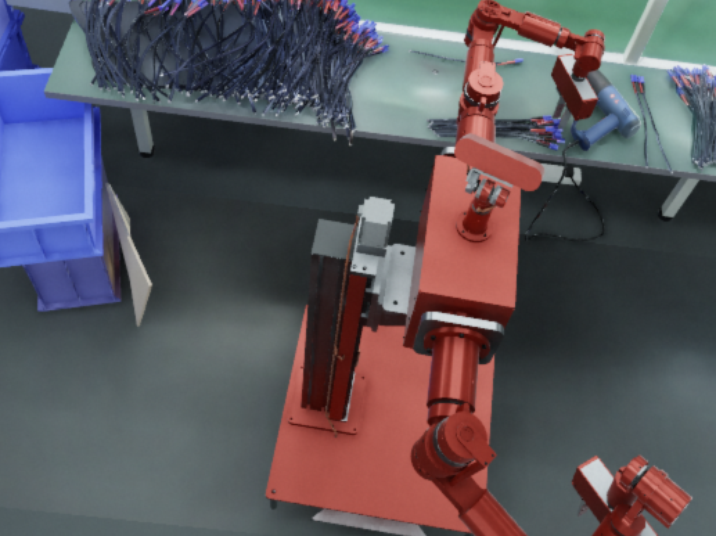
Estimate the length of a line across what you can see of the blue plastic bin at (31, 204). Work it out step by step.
True span ≈ 54.3 cm
Edge pixels: (32, 69), (32, 263)
Span in pixels = 263 − 69 = 194 px
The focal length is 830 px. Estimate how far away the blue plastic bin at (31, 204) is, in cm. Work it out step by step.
Distance = focal length × true span ÷ span in pixels = 830 × 54.3 ÷ 194 = 232.3 cm
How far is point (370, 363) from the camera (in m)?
2.358
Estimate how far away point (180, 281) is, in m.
2.736
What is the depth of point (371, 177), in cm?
306.2
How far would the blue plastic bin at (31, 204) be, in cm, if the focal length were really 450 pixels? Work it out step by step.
Distance = focal length × true span ÷ span in pixels = 450 × 54.3 ÷ 194 = 126.0 cm
